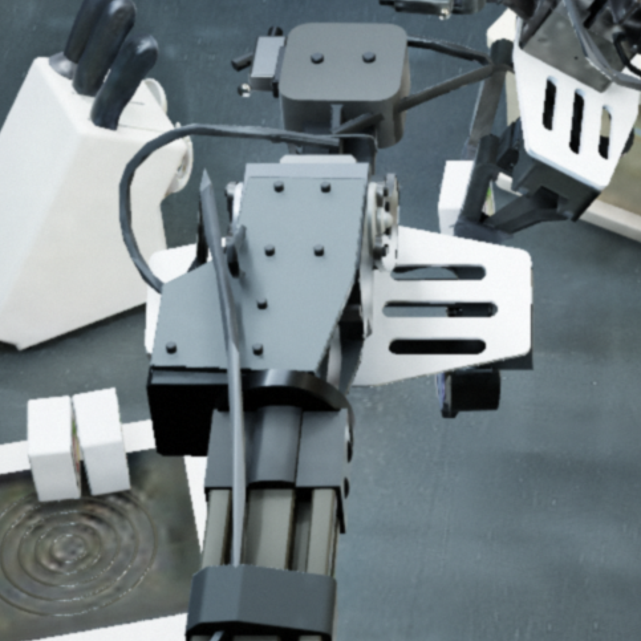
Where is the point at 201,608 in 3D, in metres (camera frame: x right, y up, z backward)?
(-0.036, -0.087, -0.896)

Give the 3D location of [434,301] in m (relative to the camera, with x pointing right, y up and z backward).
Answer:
(0.044, 0.007, -1.150)

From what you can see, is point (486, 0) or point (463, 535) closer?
point (486, 0)

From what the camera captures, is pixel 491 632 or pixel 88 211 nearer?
pixel 491 632

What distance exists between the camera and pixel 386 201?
1055 mm

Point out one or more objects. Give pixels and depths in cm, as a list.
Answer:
- white rectangular block (53,469): 145.2 cm
- black handled knife (118,11): 152.6 cm

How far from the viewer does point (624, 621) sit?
143.2 centimetres

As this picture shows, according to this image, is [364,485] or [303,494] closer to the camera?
[303,494]

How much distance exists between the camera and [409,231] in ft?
3.798

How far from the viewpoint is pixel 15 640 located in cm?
140.8

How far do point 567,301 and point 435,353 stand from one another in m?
0.446

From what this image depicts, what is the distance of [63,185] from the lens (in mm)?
1532

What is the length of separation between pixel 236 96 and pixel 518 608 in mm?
427

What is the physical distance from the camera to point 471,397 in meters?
1.179

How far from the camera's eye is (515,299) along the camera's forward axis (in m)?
1.145

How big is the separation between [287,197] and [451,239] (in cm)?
14.6

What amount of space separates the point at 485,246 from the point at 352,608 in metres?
0.346

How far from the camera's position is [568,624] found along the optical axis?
1.433m
